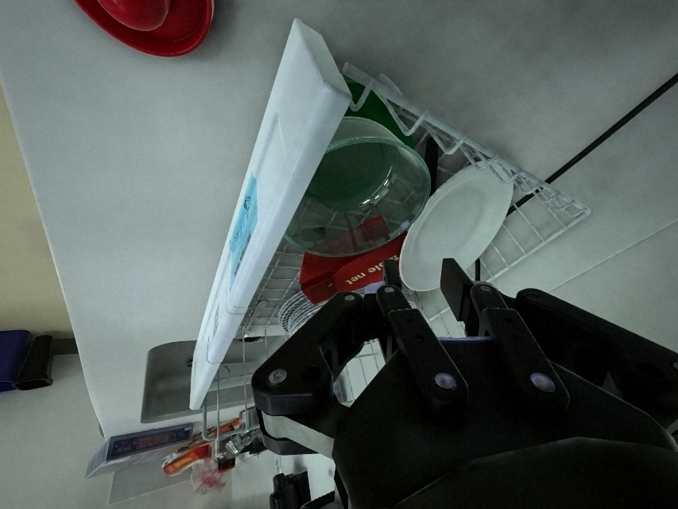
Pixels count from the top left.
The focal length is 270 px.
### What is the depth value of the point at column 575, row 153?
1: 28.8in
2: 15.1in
2

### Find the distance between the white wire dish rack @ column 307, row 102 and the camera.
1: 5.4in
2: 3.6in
1

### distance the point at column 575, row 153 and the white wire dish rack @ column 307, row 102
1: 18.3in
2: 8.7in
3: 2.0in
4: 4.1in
1

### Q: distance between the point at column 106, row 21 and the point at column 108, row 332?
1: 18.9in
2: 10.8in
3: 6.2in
1

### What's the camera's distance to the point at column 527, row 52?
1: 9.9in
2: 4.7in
1

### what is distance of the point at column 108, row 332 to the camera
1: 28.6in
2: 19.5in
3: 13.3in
2

